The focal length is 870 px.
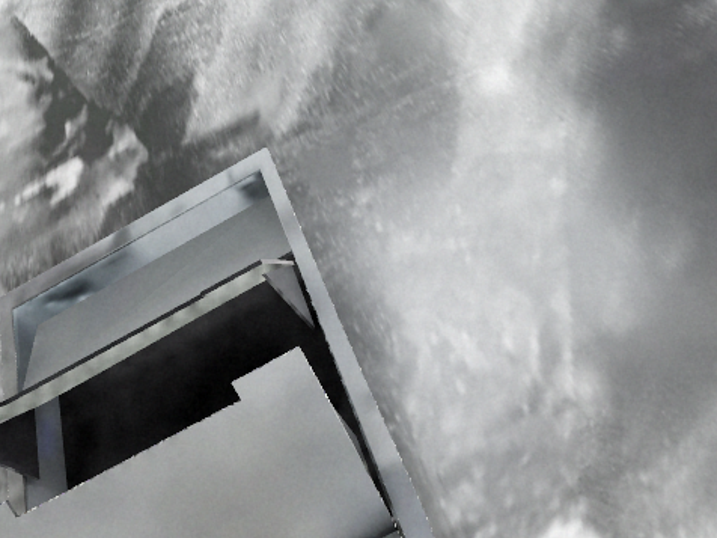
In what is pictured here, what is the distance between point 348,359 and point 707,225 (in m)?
0.197

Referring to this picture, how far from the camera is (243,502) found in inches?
16.45

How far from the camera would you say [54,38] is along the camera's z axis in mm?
788

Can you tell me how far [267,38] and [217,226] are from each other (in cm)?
16.5

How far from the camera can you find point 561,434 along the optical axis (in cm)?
41.4

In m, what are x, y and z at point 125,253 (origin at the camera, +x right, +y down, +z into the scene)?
(-0.162, -0.011, 0.599)

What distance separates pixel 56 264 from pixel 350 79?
24.7cm

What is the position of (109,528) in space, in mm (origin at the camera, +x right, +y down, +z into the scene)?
(-119, 123, 419)

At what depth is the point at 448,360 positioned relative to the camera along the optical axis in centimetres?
45.6

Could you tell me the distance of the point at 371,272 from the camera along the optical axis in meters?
0.505

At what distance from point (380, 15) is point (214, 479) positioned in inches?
14.51

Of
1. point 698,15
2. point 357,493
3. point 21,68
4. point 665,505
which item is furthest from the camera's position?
point 21,68

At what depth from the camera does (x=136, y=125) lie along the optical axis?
666mm

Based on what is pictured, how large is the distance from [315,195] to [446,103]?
0.339 feet

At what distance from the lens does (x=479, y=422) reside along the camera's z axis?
0.431 metres

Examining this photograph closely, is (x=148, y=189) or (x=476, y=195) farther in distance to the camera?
(x=148, y=189)

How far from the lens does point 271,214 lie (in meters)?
0.582

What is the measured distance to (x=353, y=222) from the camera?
1.742 feet

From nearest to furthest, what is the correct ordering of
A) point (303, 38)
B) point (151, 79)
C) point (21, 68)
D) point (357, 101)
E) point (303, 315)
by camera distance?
point (303, 315)
point (357, 101)
point (303, 38)
point (151, 79)
point (21, 68)

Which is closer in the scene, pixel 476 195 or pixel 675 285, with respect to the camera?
pixel 675 285

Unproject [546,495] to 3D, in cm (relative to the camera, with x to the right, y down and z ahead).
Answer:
(8.4, 10.1, 40.1)

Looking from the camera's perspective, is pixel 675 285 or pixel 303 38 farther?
pixel 303 38
